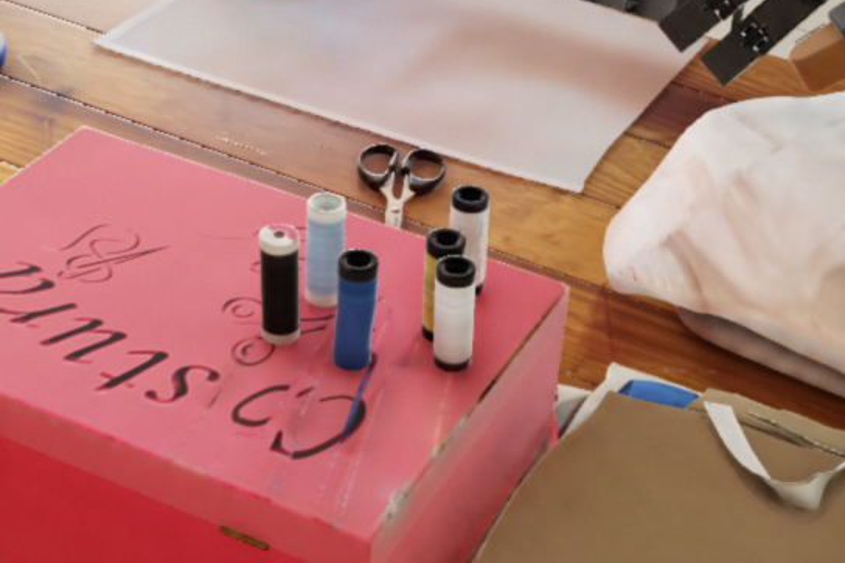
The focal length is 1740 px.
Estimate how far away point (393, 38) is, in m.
1.327
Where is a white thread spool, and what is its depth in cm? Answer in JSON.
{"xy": [459, 341], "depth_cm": 80.4}
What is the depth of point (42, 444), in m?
0.779
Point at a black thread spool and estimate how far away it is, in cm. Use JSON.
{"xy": [277, 260], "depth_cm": 79.5}
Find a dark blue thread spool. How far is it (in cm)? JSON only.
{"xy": [361, 276], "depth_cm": 78.1}
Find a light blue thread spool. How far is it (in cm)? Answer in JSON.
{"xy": [320, 277], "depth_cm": 84.0}
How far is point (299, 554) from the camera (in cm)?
73.7
